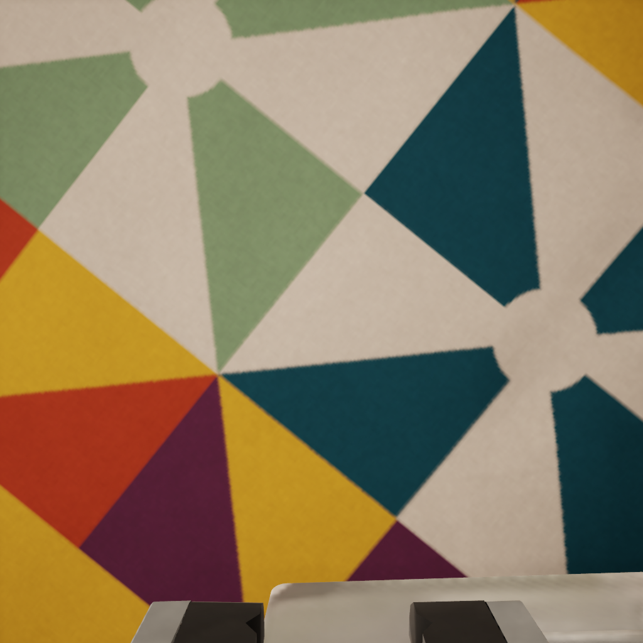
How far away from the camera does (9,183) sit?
0.264m

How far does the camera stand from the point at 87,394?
26.7cm

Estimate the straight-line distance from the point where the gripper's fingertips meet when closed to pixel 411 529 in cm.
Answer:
18.4

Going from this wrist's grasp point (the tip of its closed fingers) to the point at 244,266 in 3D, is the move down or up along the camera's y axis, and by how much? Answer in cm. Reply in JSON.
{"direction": "up", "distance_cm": 6.8}

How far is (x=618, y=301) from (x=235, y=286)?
155 millimetres

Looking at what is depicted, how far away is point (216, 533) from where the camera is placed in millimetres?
268

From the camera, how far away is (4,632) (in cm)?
27.3

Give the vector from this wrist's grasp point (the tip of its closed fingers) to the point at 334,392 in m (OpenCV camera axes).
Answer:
(0.003, -0.016, 0.175)

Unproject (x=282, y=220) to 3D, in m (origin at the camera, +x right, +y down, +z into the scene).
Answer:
(-0.016, -0.041, 0.262)

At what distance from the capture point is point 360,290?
26.2 cm

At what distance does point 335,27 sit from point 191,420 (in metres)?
0.170

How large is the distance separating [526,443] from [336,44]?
179mm

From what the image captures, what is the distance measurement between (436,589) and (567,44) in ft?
0.695

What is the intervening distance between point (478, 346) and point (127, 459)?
153 mm

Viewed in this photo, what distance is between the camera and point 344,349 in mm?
263

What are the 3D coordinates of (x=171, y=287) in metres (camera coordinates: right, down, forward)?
(-0.062, -0.014, 0.264)

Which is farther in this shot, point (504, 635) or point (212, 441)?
point (212, 441)

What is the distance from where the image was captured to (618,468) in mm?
260

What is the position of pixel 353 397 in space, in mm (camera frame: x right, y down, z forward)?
(13, 31, 264)

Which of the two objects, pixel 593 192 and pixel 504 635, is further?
pixel 593 192

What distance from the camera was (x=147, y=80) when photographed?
26.1 centimetres

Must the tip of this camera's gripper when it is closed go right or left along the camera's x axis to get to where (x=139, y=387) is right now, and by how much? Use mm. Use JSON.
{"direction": "left", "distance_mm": 78}

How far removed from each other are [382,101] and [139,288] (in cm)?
12.5

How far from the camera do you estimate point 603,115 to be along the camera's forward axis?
254 millimetres
